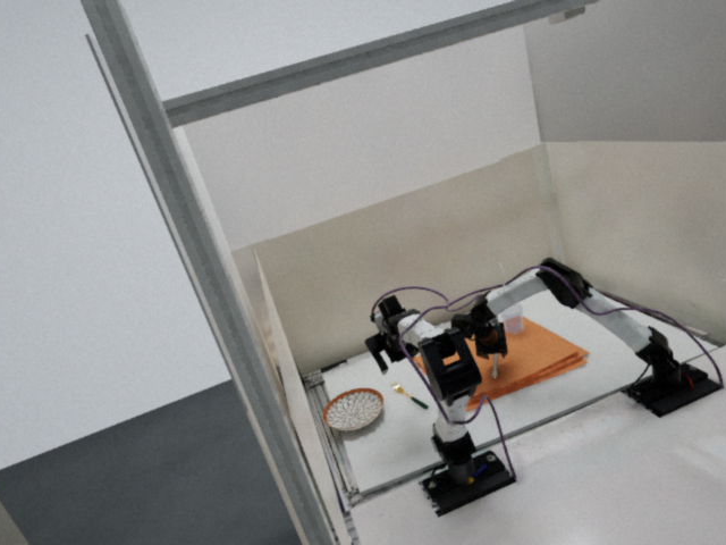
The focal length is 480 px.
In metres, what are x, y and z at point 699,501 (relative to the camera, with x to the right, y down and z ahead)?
(0.685, 0.467, 1.001)

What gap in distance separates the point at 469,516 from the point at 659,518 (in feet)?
1.249

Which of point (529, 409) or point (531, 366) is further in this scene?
point (531, 366)

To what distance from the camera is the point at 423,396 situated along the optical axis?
1564mm

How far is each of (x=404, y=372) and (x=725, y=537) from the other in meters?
0.972

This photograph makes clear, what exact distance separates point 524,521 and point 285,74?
1.020 meters

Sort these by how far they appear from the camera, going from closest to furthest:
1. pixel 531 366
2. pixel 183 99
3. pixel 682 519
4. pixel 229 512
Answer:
1. pixel 183 99
2. pixel 682 519
3. pixel 531 366
4. pixel 229 512

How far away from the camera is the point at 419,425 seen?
4.727 ft

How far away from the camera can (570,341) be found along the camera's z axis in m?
1.631

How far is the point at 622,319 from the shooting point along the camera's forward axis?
4.140 feet

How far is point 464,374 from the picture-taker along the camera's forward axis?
970 millimetres

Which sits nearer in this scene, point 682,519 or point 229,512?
point 682,519

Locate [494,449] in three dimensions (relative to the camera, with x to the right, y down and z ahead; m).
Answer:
(0.343, 0.464, 1.273)

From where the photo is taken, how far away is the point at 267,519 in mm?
2282

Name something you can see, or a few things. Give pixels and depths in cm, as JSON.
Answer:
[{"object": "white patterned plate", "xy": [337, 411], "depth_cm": 159.7}]

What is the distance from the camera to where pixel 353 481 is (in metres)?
1.314

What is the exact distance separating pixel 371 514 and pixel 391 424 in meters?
0.332

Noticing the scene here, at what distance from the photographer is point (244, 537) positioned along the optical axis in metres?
2.215
